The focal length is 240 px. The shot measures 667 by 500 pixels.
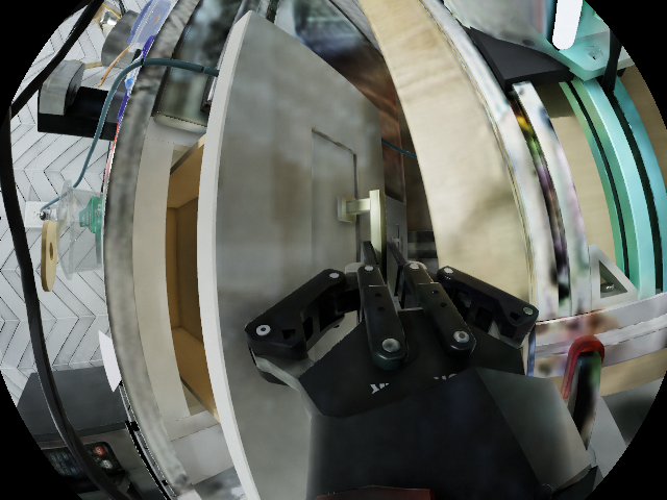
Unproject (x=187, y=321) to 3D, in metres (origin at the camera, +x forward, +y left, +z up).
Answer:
(0.472, 0.334, -0.163)

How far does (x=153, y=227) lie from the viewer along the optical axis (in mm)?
219

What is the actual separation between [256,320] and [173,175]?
1.030ft

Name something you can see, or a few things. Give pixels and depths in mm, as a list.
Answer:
- dark teal power cable [126, 72]: 142 mm

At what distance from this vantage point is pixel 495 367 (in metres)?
0.063

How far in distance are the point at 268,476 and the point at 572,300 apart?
209mm

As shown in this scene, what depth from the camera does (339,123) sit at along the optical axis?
17.2cm

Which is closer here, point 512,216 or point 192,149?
point 512,216

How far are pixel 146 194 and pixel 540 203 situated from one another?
342 millimetres

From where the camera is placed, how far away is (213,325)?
0.097m

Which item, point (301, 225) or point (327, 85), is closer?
point (301, 225)

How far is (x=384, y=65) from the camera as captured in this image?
0.743 meters

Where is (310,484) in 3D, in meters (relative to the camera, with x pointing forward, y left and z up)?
(0.039, 0.006, -0.056)

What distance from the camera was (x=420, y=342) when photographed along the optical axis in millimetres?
79

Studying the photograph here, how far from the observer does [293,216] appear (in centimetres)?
13.4

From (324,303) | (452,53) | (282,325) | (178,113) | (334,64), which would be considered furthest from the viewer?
(334,64)

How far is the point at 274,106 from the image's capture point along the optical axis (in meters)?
0.120

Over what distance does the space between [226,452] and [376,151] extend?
1.486 feet
